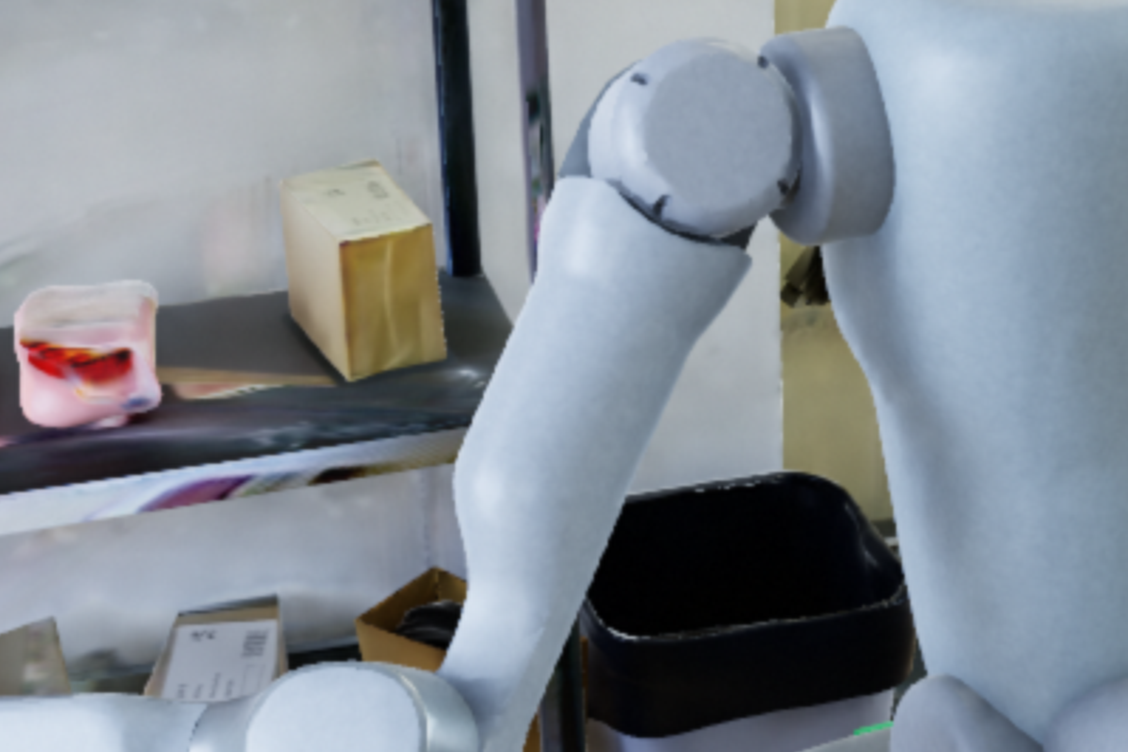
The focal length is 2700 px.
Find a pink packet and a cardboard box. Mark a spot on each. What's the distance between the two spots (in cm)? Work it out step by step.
Pink packet: at (89, 363), depth ≈ 181.6 cm
Cardboard box: at (377, 303), depth ≈ 188.3 cm
Gap across the image ≈ 19.4 cm
Depth gap = 188.3 - 181.6 = 6.7 cm
Straight-line distance = sqrt(gap across the image^2 + depth gap^2) = sqrt(19.4^2 + 6.7^2) = 20.5 cm
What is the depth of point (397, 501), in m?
2.184
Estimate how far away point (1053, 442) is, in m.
1.407
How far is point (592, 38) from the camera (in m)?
2.065
